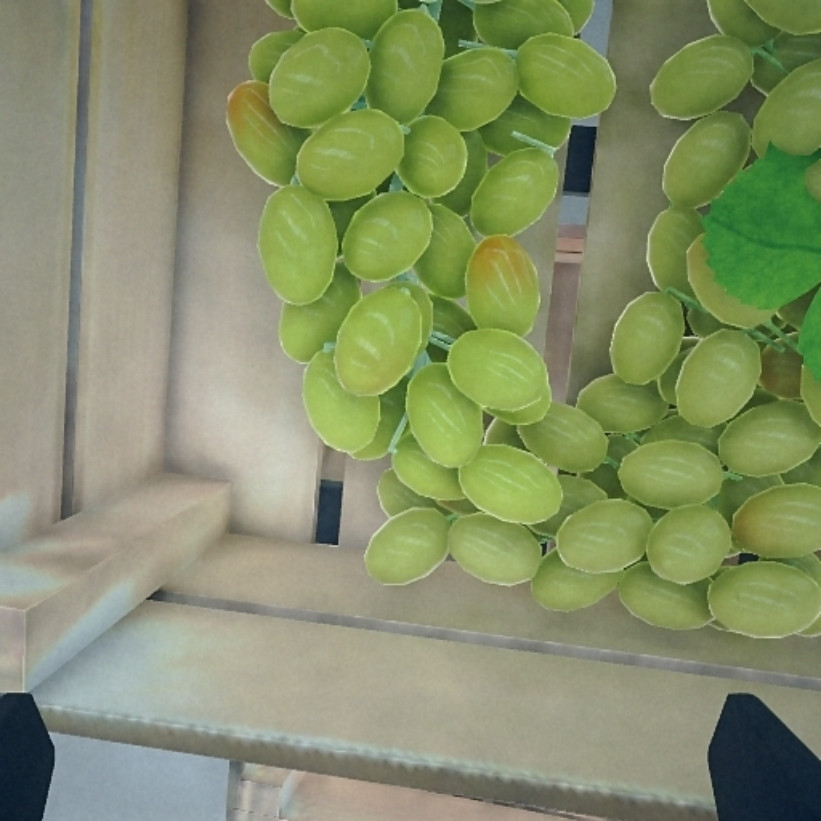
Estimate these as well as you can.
How far ahead along the tool axis is point 254,659 from the TCP?
~2.5 in

Horizontally speaking, is point 254,659 right of the tool tip? Answer yes or no.
no

2 in forward along the gripper axis — would that still leave it short of point 802,703? Answer yes or no.
yes

Looking at the image, how far left or right of the fingertips is point 802,703?
right: 4.0 in

what's the forward distance to point 462,784 from the fingertips along the gripper's pointing direction
~1.0 in

Gripper needs to go left or right to reach point 462,784?
right

